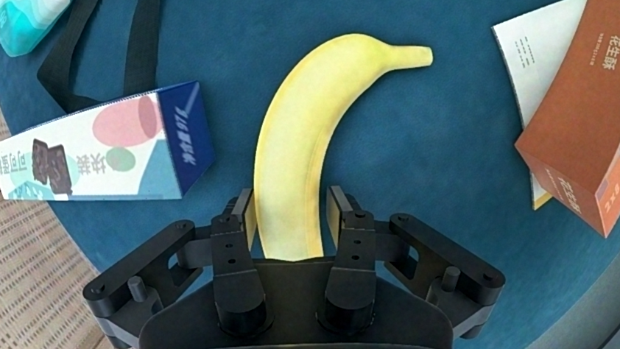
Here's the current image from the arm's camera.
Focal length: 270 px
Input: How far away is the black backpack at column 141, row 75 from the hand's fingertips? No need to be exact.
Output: About 5 in
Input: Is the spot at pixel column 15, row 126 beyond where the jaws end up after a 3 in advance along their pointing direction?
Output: No
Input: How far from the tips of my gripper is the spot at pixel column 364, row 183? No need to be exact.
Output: About 2 in
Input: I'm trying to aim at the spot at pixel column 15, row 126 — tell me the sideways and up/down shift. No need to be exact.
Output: 11 in left and 2 in up
